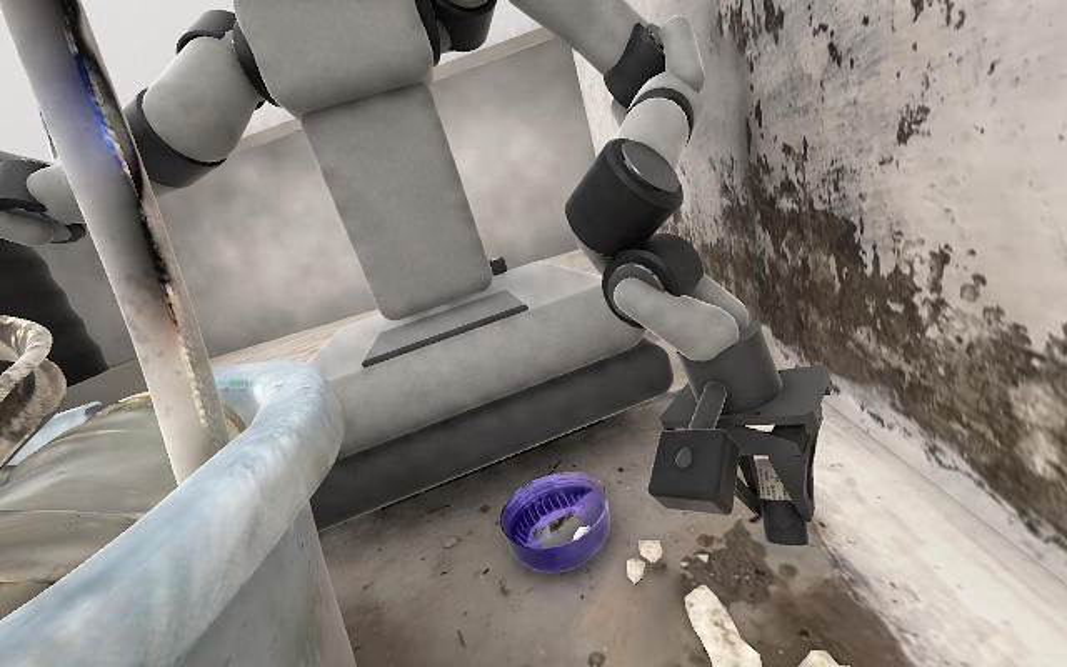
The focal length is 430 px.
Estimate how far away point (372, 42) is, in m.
0.49
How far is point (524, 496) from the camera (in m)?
0.45
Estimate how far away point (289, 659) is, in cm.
16.8
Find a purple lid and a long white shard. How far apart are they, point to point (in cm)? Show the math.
Purple lid: pixel (530, 514), depth ≈ 45.5 cm
Long white shard: pixel (731, 651), depth ≈ 27.8 cm
Offset across the image ≈ 13.1 cm
Depth offset = 45.5 - 27.8 = 17.7 cm
Total distance = √(offset across the image² + depth offset²) = √(13.1² + 17.7²) = 22.0 cm
